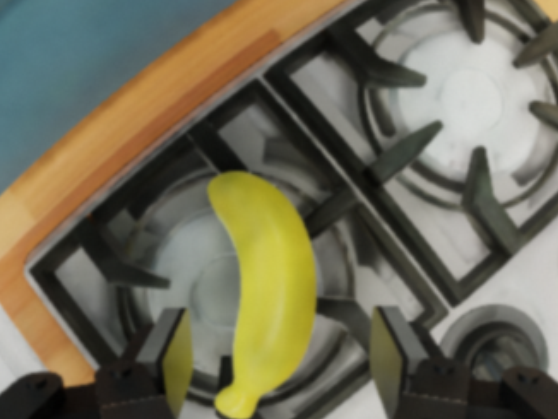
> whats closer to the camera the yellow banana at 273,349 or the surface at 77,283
the yellow banana at 273,349
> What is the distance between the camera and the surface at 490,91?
roughly 236 mm
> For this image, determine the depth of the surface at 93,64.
roughly 173 mm
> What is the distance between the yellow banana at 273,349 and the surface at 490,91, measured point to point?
roughly 159 mm
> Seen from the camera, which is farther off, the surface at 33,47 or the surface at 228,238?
the surface at 228,238
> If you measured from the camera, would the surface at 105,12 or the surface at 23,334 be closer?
the surface at 105,12
